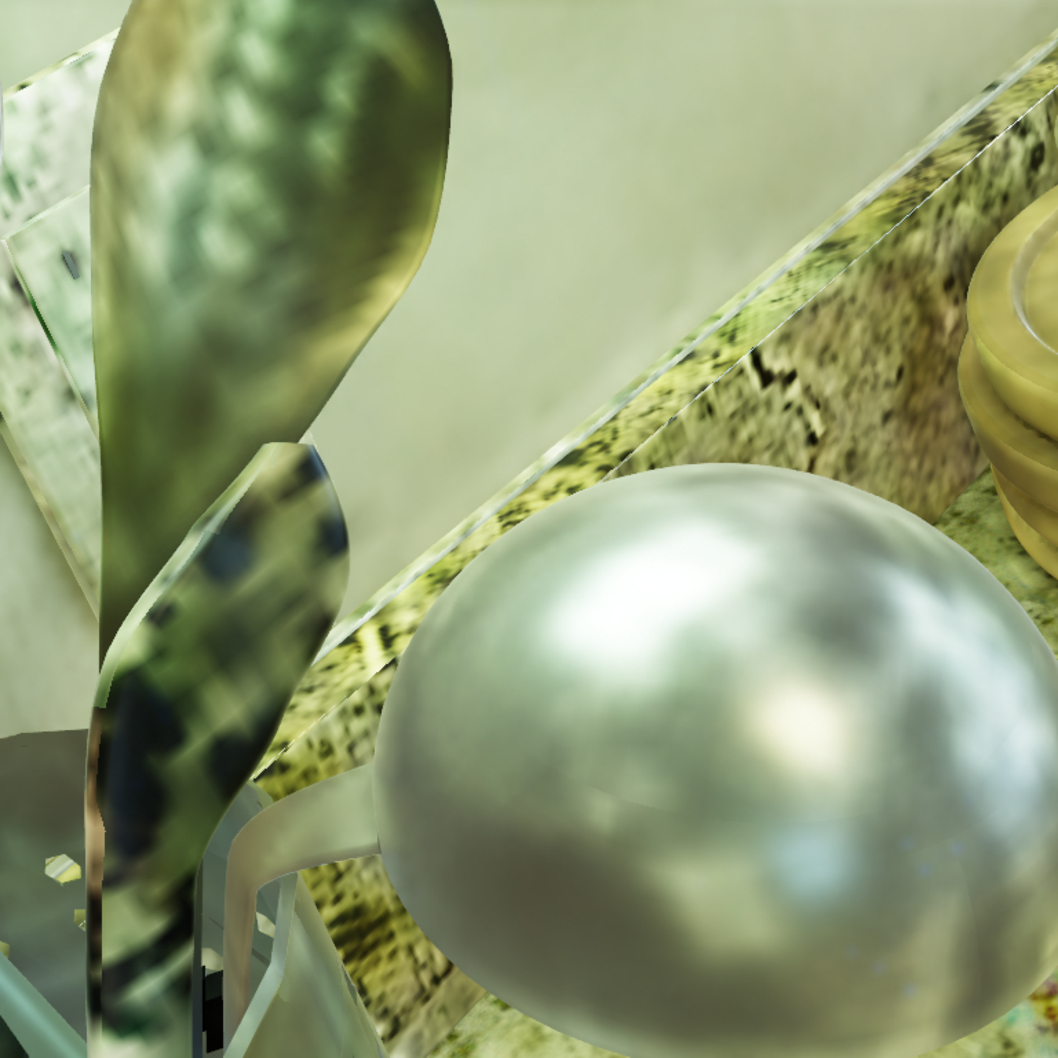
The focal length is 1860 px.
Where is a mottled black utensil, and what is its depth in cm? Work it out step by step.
Pixel: (237, 588)
Endpoints: (86, 1041), (286, 442)
Apparent size = √((286 − 86)² + (1041 − 442)²) = 632 px
Physical size ≈ 8.1 cm
Depth = focal length × physical size ÷ apparent size = 1860 × 8.1 ÷ 632 = 23.8 cm
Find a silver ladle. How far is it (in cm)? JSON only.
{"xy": [882, 732], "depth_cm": 19.3}
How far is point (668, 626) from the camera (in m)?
0.198
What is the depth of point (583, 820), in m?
0.194
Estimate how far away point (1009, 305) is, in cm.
52.6
